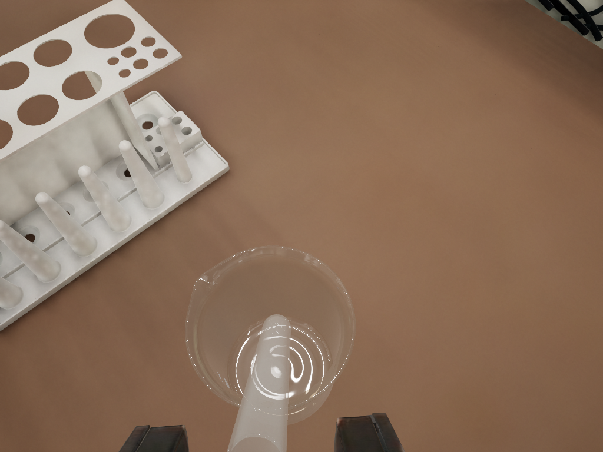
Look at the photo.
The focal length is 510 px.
quick check: the white test tube rack at pixel (73, 149) left or right of the tool tip
Answer:
To grasp the white test tube rack at pixel (73, 149), the jaws have to slide left.
Specify the displacement of the fingertips to the spot at pixel (541, 11), resolved along the gripper's left-right, up-down and forward-back axes. (Unit: centimeters)
Answer:
Seen from the gripper's frame, the fingertips reach the spot at pixel (541, 11) by moving 23.0 cm right, 24.9 cm up and 28.2 cm forward.
Distance-wise, which is closer to the fingertips: the translucent test tube at pixel (265, 382) or the spot at pixel (267, 156)?
Answer:
Of the translucent test tube at pixel (265, 382) and the spot at pixel (267, 156), the one the claw is nearest to is the translucent test tube at pixel (265, 382).
Vertical misalignment, gripper frame, to the white test tube rack at pixel (73, 149): how much and which way (centimeters)?
Answer:
The gripper's vertical error to the white test tube rack at pixel (73, 149), expressed in its own frame, is 11.8 cm up.
How far in front of the end effector tip, along its axis, is the white test tube rack at pixel (73, 149) (centimeters)?
Answer:
Along the tool axis, the white test tube rack at pixel (73, 149) sits beyond the tool tip by 20.1 cm.
